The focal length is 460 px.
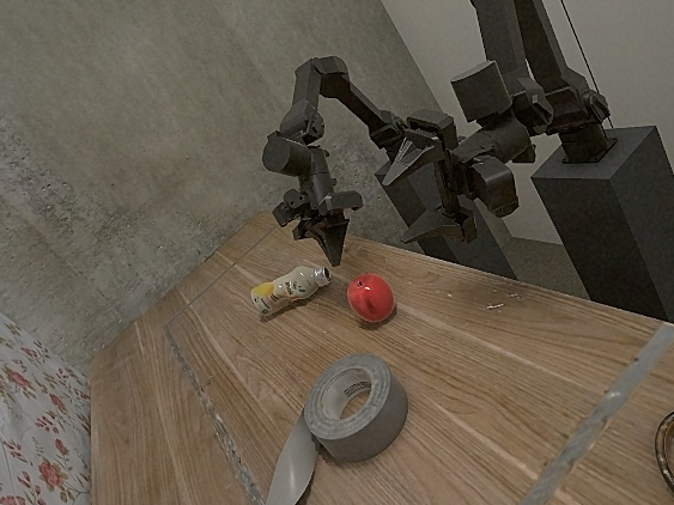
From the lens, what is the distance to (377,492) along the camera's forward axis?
0.56 m

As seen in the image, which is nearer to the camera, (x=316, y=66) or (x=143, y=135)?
(x=316, y=66)

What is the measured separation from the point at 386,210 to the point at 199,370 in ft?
3.53

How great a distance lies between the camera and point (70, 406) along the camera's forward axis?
3.671ft

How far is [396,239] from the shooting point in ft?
6.23

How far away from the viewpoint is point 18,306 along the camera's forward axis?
4.244 feet

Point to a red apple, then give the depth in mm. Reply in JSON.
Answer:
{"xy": [374, 305], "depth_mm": 754}

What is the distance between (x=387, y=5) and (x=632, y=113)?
2.906 ft

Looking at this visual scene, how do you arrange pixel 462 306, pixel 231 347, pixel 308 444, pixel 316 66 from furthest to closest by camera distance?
pixel 231 347 → pixel 316 66 → pixel 462 306 → pixel 308 444

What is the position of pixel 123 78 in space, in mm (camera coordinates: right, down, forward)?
(-655, -535, 1314)

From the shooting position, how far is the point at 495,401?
1.865 ft

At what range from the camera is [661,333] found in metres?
0.53

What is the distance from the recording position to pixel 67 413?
1073mm

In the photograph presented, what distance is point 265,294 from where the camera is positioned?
0.96m

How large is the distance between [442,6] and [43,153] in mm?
1346

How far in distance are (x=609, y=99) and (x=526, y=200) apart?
0.62 m

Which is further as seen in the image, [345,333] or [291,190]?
[345,333]

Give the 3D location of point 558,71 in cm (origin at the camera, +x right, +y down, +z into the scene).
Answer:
(33.7, -28.2, 72.8)

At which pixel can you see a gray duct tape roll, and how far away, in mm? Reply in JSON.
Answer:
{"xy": [342, 379], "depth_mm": 672}
